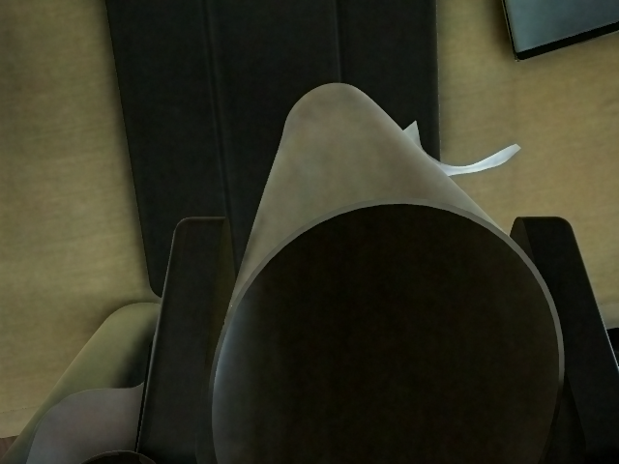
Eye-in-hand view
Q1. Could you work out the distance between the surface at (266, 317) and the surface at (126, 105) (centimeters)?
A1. 29.8 cm.

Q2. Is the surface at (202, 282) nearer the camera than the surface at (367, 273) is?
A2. Yep.

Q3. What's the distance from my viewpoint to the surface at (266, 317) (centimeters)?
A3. 13.7 cm.

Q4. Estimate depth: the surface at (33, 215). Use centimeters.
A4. 42.9 cm.

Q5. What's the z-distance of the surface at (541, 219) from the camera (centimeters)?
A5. 9.3 cm.

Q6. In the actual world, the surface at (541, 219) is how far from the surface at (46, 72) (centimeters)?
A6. 38.0 cm.

